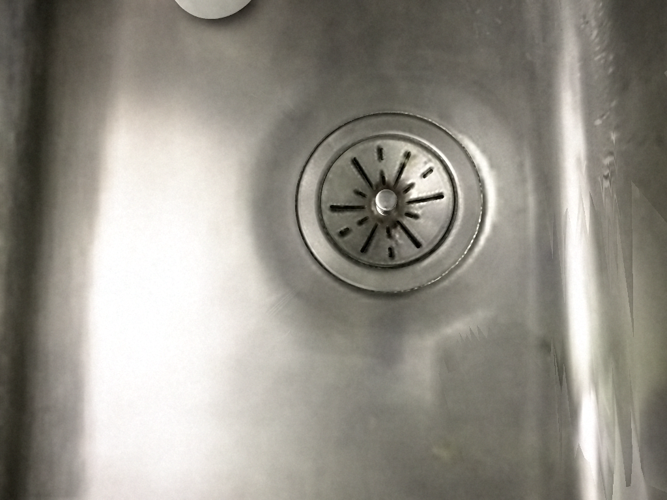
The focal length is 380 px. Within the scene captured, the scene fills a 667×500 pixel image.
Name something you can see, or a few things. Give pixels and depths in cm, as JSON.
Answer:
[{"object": "sink basket strainer", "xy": [367, 183], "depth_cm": 25.6}]

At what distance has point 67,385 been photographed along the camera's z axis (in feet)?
0.799

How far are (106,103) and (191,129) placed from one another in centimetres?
6.5

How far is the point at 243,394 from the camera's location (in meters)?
0.232

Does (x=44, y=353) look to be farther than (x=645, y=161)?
Yes

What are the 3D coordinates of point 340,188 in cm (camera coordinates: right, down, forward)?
(0.5, -4.0, 25.2)

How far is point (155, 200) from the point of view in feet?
0.829

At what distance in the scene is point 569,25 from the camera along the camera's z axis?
0.221m

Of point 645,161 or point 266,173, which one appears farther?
point 266,173

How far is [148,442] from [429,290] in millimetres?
195

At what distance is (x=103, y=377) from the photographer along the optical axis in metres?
0.243

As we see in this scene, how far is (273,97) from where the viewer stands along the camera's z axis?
251 millimetres

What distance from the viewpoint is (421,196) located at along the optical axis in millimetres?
249

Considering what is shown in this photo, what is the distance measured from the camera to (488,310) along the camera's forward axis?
21.9 cm

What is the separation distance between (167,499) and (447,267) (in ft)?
0.714

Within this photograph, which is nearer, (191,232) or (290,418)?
(290,418)

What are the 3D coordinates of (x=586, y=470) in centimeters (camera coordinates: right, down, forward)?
(13.1, 11.4, 19.9)

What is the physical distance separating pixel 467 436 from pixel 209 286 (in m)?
0.175
